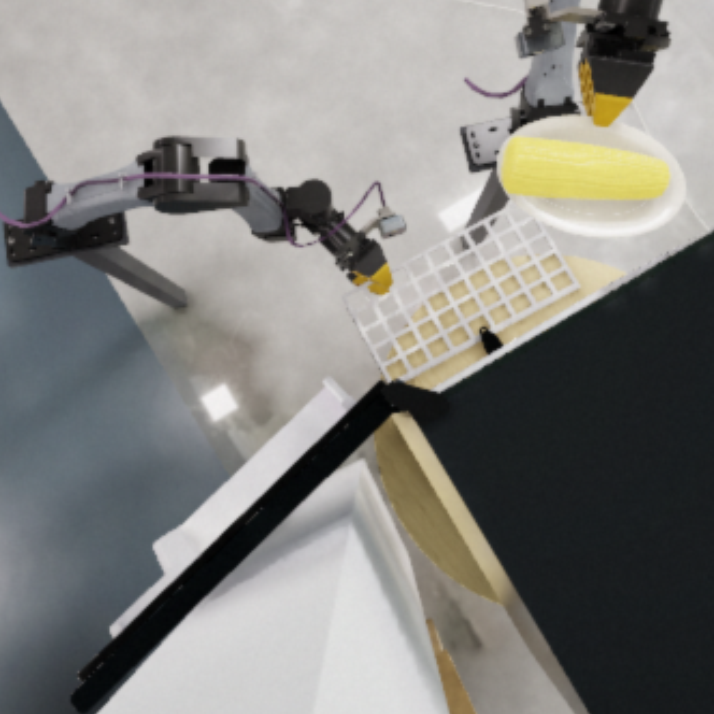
How far into the scene is the point at (168, 241), counting from the camera? Roughly is fine. Don't use digits.
One hundred ninety centimetres.
How far into the scene is the yellow corn cob at (568, 168), counting from the camera? Roughly is fine. Don't use digits.
Sixty-six centimetres.
How far into the scene is the point at (530, 553), counting from the camera? Roughly is fine. Don't use digits.
Sixty-five centimetres.
How far into the scene is the point at (104, 506), counting from the camera? Roughly is fine. Don't use digits.
One hundred eighty-five centimetres.
How far into the scene is the point at (489, 67), counting from the camera? Roughly is fine. Don't use digits.
One hundred ninety-two centimetres.
How far into the scene is the point at (353, 136), counting from the camera? Roughly is fine. Don't use digits.
One hundred ninety-one centimetres.
